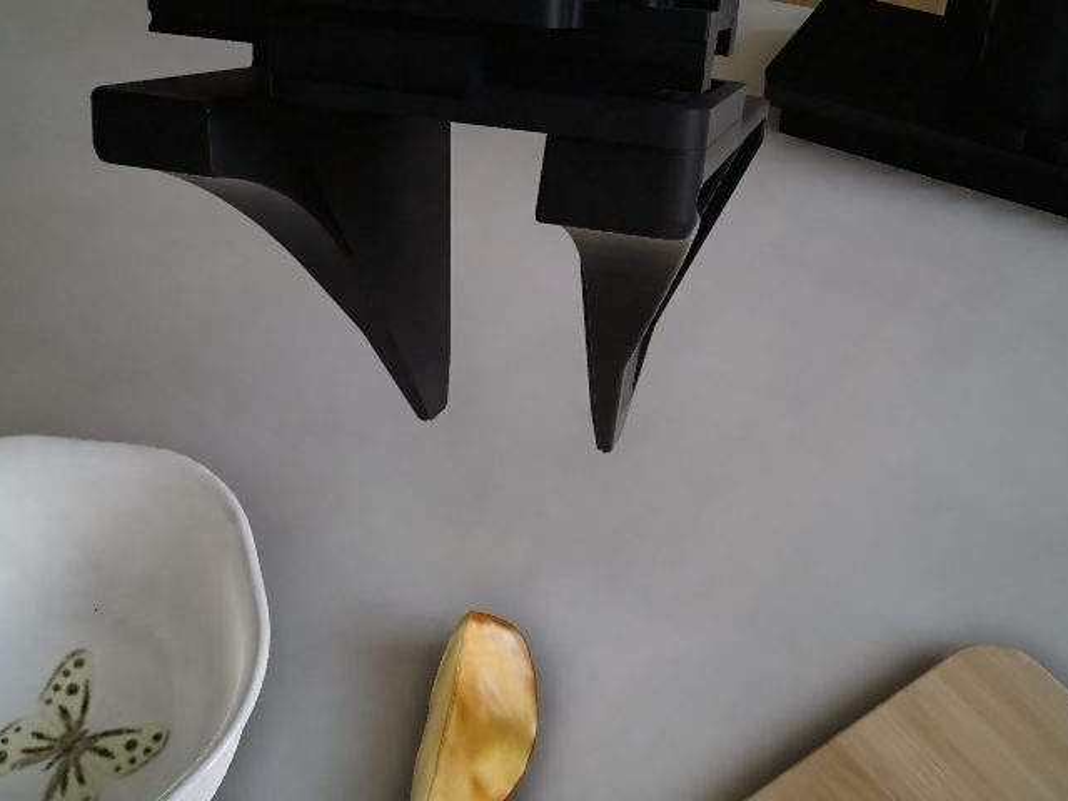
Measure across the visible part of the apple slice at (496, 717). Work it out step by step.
Actual size ≈ 2.7 cm
Edge pixels: (429, 702), (537, 727)
Size in the image = √((537 − 429)² + (727 − 702)²) = 111 px
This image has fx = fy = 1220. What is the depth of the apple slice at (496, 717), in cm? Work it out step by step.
Depth = focal length × actual size ÷ size in the image = 1220 × 2.7 ÷ 111 = 29.7 cm
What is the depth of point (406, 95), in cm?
16.1
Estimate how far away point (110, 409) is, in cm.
38.0
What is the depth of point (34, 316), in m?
0.411
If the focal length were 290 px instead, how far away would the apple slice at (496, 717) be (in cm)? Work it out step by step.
Depth = focal length × actual size ÷ size in the image = 290 × 2.7 ÷ 111 = 7.1 cm
